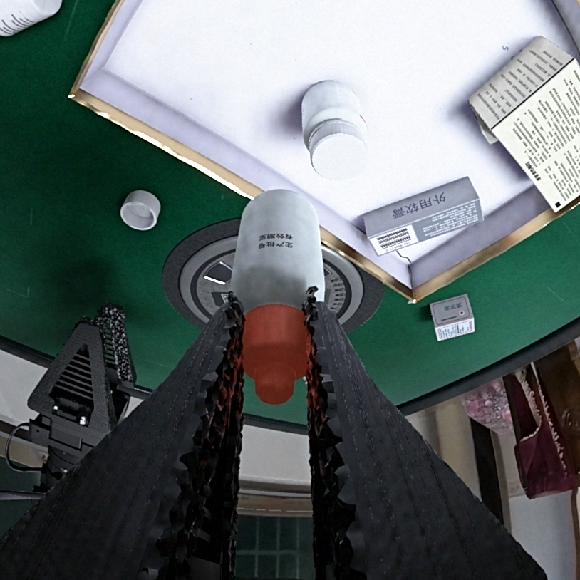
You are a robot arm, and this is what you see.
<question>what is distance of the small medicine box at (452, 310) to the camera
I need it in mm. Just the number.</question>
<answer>381</answer>
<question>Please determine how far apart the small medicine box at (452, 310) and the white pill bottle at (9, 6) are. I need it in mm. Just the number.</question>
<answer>456</answer>
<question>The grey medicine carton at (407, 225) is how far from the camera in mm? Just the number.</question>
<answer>260</answer>
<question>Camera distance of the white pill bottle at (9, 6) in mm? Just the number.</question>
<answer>116</answer>
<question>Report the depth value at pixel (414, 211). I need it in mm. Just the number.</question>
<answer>261</answer>
